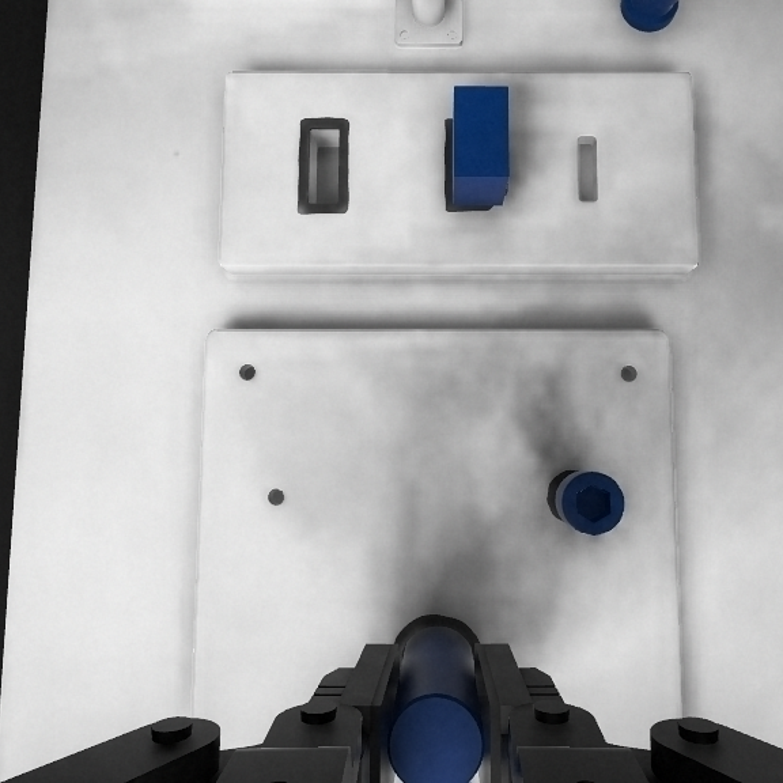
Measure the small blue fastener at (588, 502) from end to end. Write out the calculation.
Actual size ≈ 1.4 cm
Edges: (555, 502), (625, 502)
Apparent size = 625 − 555 = 70 px
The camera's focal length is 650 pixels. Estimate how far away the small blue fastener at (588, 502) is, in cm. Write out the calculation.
Distance = focal length × actual size ÷ apparent size = 650 × 1.4 ÷ 70 = 13.0 cm
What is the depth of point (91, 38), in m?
0.172
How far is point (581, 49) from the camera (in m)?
0.171
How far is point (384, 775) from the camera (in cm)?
10.2
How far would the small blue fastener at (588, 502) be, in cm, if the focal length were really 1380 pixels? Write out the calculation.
Distance = focal length × actual size ÷ apparent size = 1380 × 1.4 ÷ 70 = 27.6 cm
